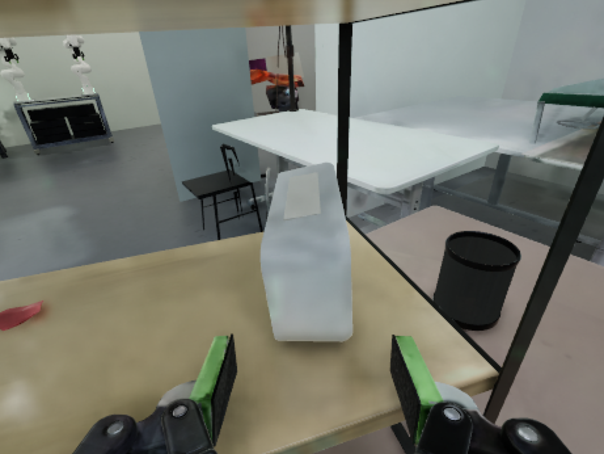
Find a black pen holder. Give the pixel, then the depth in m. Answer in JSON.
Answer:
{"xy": [493, 257], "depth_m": 0.427}

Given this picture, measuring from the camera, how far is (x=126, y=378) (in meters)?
0.173

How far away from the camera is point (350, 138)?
1.355 m

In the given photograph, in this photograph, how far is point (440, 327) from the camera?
20.0cm

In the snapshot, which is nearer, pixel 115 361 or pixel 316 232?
pixel 316 232

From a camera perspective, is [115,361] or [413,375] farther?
[115,361]

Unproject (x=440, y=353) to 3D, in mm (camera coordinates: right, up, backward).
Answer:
(78, -71, -183)

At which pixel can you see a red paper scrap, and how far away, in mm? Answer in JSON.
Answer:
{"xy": [5, 322], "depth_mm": 211}

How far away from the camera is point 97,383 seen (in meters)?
0.170

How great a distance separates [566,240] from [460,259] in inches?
10.32

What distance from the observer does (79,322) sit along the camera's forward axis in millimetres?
212

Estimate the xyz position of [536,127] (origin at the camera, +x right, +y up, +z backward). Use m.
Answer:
(0.939, 0.394, -1.353)

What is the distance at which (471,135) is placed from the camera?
5.259 feet

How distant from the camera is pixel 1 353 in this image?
0.190 meters

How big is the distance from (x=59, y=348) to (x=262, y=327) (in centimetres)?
12.5

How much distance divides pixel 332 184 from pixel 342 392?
0.403 feet

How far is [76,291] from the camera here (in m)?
0.241

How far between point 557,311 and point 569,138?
138.2cm

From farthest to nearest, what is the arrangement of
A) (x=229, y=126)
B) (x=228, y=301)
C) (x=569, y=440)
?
(x=229, y=126) > (x=569, y=440) > (x=228, y=301)
